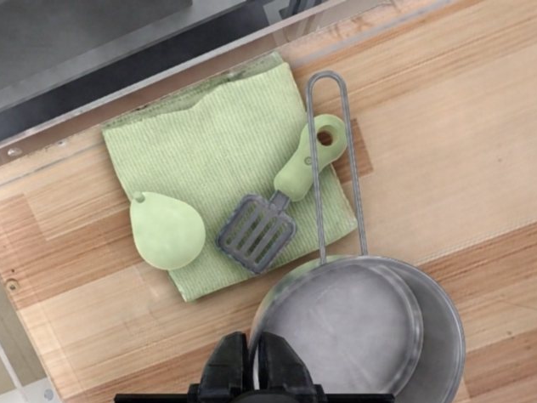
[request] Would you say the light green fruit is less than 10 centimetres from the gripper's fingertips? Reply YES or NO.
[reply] YES
